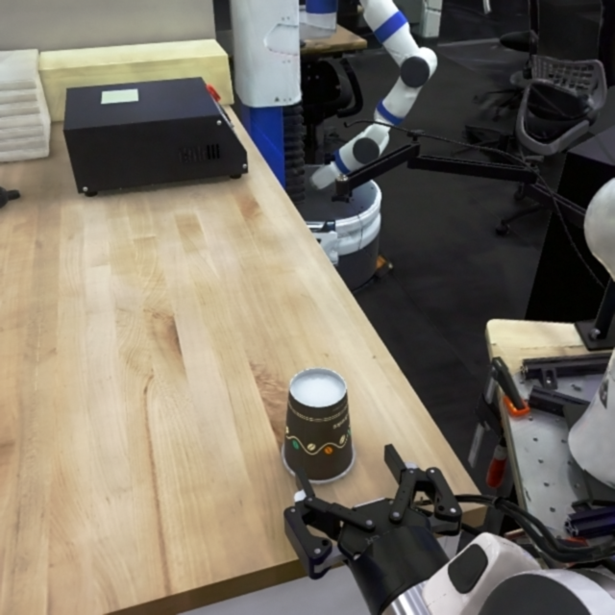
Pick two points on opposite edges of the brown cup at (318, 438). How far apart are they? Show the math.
Actual size ~ 12.8 cm
Edges: (318, 368), (318, 484)
Size in the image = 484 - 368 = 116 px
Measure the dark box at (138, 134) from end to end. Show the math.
Actual size ~ 32.5 cm
Edges: (66, 144), (232, 123)
Size in the image = sqrt((232 - 66)**2 + (144 - 123)**2) = 167 px
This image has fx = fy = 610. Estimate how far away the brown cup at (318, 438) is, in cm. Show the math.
Depth = focal length * actual size / size in the image = 610 * 12.8 / 116 = 67.3 cm
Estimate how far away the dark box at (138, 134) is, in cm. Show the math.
Depth = focal length * actual size / size in the image = 610 * 32.5 / 167 = 118.7 cm
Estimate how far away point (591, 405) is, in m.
0.813
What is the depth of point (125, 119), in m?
1.212
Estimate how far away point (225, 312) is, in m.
0.938
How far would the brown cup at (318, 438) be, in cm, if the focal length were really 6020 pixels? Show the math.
Depth = focal length * actual size / size in the image = 6020 * 12.8 / 116 = 664.3 cm
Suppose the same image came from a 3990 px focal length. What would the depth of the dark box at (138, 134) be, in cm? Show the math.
Depth = focal length * actual size / size in the image = 3990 * 32.5 / 167 = 776.5 cm
